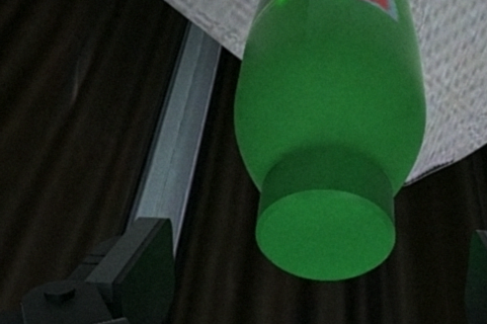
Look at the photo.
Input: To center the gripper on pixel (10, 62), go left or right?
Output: Left.
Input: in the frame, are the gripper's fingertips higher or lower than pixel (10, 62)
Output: Lower.
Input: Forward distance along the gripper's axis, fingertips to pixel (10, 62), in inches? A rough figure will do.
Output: 13 in.
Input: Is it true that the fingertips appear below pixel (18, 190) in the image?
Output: Yes.
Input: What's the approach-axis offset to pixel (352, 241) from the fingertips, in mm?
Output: 30 mm.
